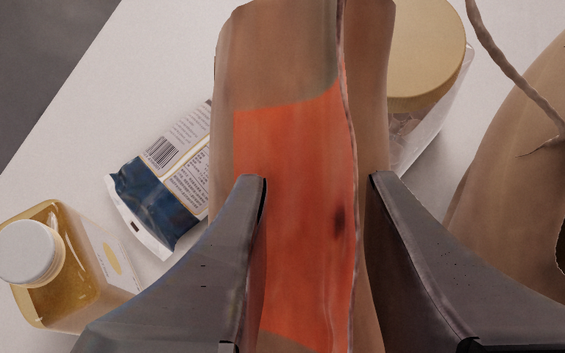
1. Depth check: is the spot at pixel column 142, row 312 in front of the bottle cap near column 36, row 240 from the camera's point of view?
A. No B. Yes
B.
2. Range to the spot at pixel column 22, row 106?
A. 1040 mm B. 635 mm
A.
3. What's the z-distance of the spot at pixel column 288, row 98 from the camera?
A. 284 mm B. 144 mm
B.
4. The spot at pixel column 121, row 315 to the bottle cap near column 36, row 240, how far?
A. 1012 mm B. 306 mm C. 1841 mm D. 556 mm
B.
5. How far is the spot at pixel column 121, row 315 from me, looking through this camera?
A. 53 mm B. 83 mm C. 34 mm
B.
